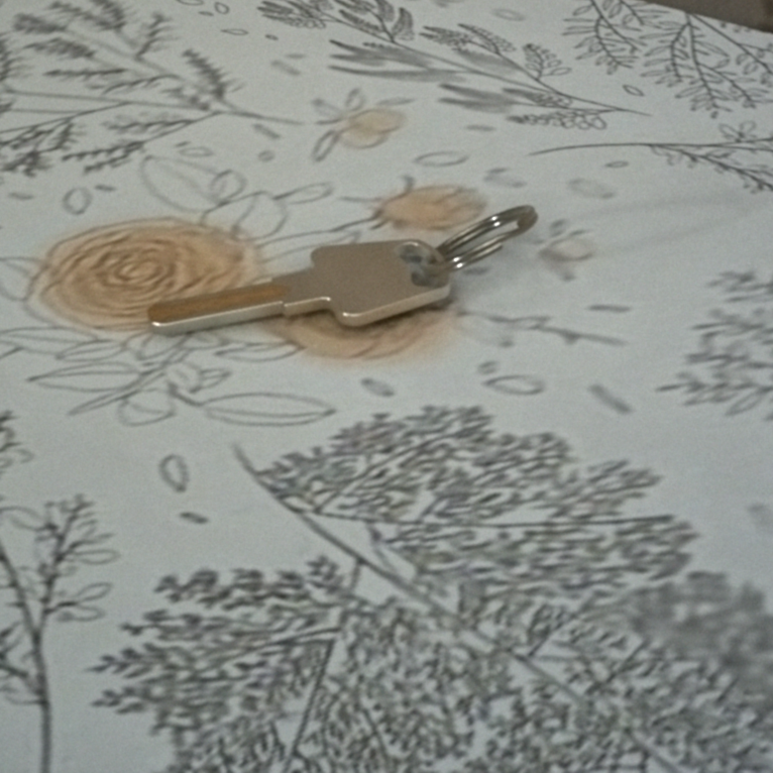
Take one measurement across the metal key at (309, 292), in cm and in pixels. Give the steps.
True size ≈ 5.9 cm
Edge pixels: (149, 325), (491, 255)
Apparent size = sqrt((491 - 149)^2 + (325 - 255)^2) = 349 px
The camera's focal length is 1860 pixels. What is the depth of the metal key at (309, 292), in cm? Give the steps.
Depth = focal length * true size / apparent size = 1860 * 5.9 / 349 = 31.4 cm
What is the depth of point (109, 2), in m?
0.445
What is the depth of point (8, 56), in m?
0.421
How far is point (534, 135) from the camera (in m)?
0.377
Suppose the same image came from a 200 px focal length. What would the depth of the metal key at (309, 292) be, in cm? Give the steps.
Depth = focal length * true size / apparent size = 200 * 5.9 / 349 = 3.4 cm
